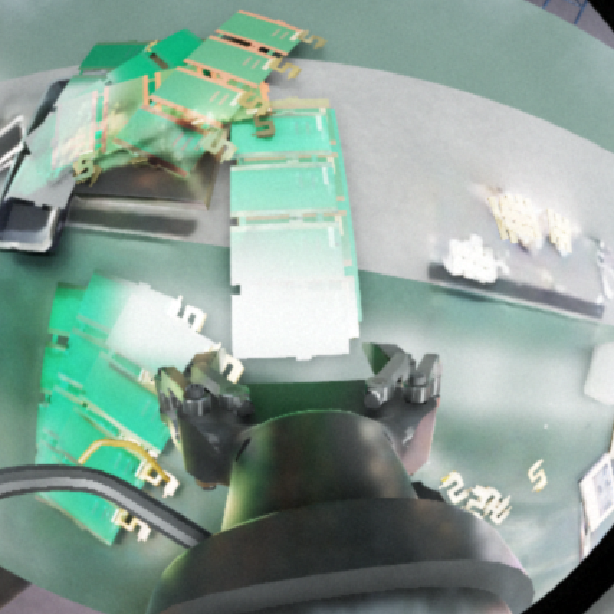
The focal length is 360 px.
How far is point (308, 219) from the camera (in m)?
0.259
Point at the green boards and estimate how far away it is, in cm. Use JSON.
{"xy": [161, 128], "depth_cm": 26.2}
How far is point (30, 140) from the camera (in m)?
0.268
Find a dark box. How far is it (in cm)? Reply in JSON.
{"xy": [115, 183], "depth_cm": 26.3}
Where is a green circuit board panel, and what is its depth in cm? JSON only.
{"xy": [314, 250], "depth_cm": 25.3}
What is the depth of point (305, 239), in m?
0.255
